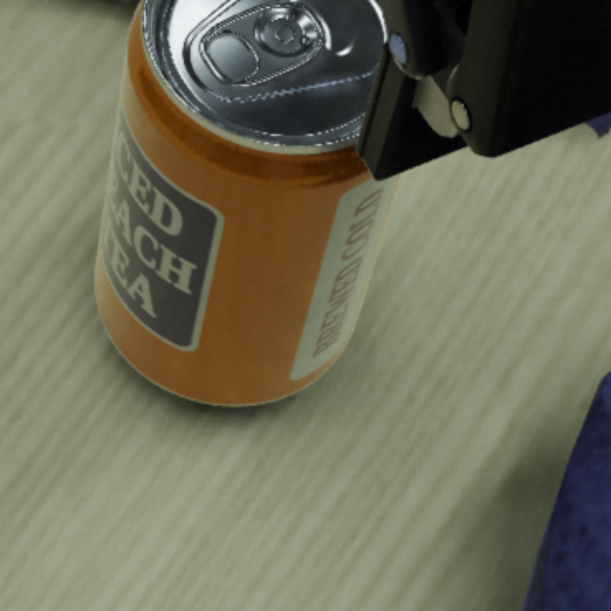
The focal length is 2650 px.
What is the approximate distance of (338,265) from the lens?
51.9 centimetres

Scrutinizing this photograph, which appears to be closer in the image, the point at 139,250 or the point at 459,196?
the point at 139,250

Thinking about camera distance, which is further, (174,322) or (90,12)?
(90,12)

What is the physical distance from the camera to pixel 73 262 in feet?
1.907

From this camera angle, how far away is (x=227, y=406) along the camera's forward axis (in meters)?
0.569

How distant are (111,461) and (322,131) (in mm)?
107

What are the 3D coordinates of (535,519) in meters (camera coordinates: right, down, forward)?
(0.049, 0.045, 0.565)

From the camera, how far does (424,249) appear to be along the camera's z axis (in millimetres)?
596

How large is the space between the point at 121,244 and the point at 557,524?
103mm

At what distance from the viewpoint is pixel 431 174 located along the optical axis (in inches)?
23.86

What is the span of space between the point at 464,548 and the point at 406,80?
0.158 metres

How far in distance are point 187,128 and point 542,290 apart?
137 millimetres

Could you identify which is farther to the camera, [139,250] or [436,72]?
[139,250]

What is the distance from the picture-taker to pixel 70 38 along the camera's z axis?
61.1 cm

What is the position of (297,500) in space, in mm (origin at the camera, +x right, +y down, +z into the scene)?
(-2, 41, 560)

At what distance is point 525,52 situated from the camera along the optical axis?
385mm

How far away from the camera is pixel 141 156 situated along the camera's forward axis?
0.501 m
